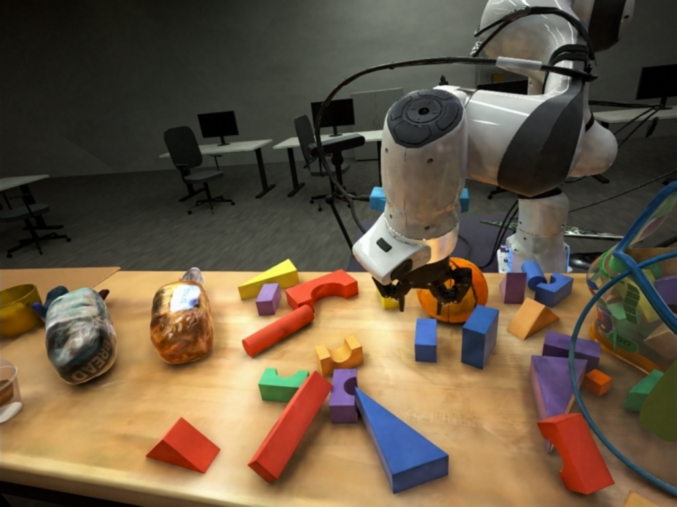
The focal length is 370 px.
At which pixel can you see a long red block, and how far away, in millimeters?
[287, 426], 503 millimeters

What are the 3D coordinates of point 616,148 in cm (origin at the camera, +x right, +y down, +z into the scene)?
(59.9, -22.6, 80.8)

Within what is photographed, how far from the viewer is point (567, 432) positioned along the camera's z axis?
1.406 feet

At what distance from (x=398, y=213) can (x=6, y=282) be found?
1.332 meters

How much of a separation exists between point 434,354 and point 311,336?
0.246 meters

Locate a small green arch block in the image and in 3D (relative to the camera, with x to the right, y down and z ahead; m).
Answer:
(271, 390), at (-0.107, 0.219, 0.597)

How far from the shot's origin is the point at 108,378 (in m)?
0.705

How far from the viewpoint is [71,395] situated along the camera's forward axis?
0.676 meters

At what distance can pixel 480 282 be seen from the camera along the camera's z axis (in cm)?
70.9

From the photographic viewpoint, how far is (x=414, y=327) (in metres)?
0.740

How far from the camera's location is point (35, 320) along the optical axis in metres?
0.893

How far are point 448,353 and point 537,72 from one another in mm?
453

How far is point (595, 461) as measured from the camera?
1.374ft

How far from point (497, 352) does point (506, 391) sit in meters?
0.087

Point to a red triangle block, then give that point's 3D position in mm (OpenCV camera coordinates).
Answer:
(198,451), at (-193, 275, 518)

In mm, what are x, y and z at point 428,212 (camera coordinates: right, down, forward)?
(91, -42, 380)

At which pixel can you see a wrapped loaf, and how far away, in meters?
(77, 338), 0.669 meters

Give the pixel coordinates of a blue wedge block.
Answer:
[393,436]

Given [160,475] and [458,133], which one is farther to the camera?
[160,475]

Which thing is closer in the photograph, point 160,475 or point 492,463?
point 492,463

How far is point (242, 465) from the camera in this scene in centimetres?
51.2

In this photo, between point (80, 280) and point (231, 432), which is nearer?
point (231, 432)
